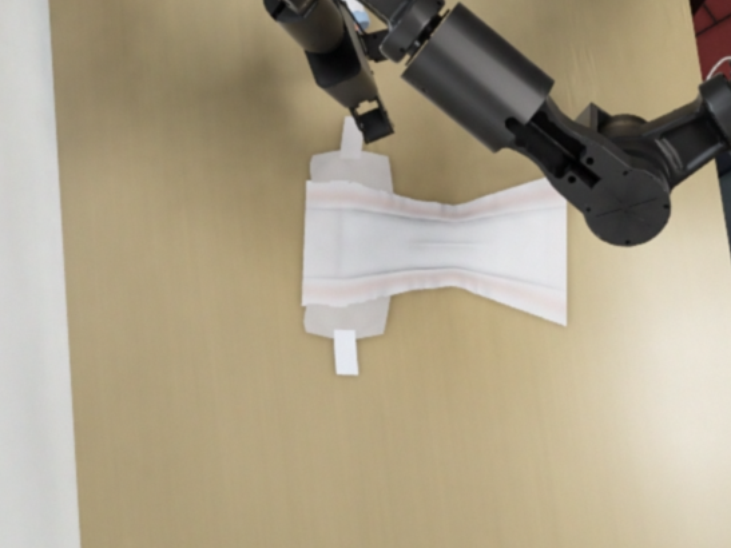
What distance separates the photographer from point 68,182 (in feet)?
3.735

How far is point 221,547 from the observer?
107.4 cm

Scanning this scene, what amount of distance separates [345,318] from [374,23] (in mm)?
377

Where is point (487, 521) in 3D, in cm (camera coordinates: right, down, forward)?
(14.3, 29.1, 105.6)

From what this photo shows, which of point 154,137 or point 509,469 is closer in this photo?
point 509,469

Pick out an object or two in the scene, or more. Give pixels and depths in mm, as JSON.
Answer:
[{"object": "white diaper", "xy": [356, 195], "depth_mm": 1107}]

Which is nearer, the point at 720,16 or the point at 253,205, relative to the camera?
the point at 253,205

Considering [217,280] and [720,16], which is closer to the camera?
[217,280]

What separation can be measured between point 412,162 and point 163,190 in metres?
0.314

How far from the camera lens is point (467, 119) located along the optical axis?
2.189 ft

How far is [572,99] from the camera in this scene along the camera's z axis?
43.53 inches

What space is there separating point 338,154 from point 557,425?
1.388ft

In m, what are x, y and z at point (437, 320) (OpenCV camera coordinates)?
(0.088, 0.056, 1.087)

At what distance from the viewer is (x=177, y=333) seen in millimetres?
1107

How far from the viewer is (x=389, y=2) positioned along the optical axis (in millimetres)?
655

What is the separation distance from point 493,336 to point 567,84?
0.326 m

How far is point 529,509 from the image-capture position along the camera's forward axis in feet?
3.460

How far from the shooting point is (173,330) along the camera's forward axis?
3.634 feet
